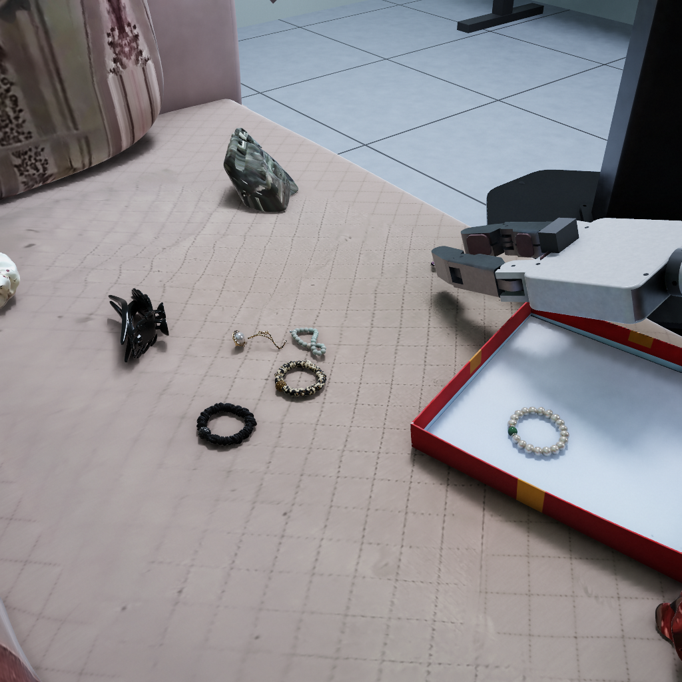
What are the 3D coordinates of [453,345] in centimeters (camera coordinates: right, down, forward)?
(13.0, 0.5, 84.0)

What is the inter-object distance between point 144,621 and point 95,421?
24.0cm

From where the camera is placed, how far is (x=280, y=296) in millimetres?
927

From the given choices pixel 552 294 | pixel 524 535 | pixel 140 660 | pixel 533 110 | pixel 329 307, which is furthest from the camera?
pixel 533 110

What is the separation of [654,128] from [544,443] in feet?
2.124

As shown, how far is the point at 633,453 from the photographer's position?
0.690 metres

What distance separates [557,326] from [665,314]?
35.8 cm

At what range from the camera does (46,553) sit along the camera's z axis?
0.624m

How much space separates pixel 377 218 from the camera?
42.47 inches

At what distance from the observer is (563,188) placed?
1443mm

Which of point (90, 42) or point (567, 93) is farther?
point (567, 93)

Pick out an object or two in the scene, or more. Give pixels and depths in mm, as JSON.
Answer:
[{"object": "black cream hair tie", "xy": [309, 391], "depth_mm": 767}, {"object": "white pearl bracelet", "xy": [555, 419], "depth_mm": 719}]

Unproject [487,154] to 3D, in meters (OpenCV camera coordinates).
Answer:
(0.441, -0.559, 2.178)

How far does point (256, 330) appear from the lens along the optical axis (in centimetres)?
87.0

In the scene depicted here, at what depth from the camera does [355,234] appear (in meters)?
1.043

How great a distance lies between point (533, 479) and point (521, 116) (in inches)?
78.45

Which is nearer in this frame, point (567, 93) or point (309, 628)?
point (309, 628)

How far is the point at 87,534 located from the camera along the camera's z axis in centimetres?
63.4
